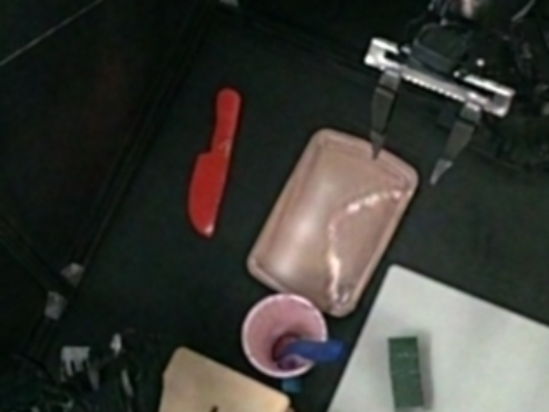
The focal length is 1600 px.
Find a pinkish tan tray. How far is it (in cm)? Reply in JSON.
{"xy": [349, 222], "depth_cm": 204.8}
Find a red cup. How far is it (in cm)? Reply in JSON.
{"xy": [276, 321], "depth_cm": 196.0}
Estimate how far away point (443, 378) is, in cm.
197.7
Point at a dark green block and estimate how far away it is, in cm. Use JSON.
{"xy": [396, 381], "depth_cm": 193.9}
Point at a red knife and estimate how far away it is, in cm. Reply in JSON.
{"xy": [203, 200], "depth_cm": 206.1}
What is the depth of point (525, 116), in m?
1.970
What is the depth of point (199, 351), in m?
2.005
